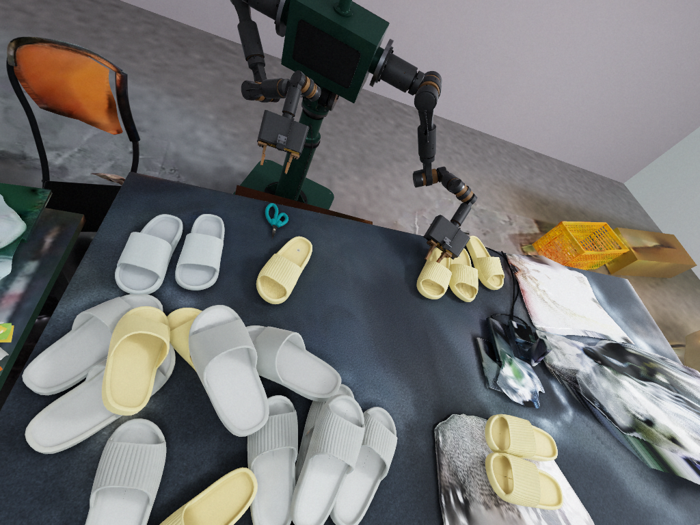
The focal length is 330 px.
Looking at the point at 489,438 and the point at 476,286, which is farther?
the point at 476,286

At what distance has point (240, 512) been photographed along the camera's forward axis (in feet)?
2.00

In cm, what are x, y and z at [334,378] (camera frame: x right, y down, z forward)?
(-3.7, 27.7, 79.9)

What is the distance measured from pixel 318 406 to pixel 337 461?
119 millimetres

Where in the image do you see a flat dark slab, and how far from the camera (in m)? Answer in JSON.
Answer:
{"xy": [489, 356], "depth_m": 1.089}

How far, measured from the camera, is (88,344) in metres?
0.70

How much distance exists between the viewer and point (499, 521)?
2.612 ft

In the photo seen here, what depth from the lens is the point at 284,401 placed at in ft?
2.51

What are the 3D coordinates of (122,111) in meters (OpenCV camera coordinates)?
(-0.858, -0.569, 1.260)

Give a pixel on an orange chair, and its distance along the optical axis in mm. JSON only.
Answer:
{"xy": [65, 71], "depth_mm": 1164}

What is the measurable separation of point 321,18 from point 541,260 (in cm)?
133.1

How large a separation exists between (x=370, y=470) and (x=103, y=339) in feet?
2.14

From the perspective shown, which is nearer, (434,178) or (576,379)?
(576,379)

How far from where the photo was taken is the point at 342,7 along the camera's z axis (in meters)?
1.12

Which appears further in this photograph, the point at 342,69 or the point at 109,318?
the point at 342,69

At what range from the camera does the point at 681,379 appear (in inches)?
49.67

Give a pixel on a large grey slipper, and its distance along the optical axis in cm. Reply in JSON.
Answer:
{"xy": [212, 333], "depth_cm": 70.3}

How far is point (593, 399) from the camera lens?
3.580 ft

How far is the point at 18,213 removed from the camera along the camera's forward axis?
90.4cm

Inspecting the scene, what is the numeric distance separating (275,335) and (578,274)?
1.49 m
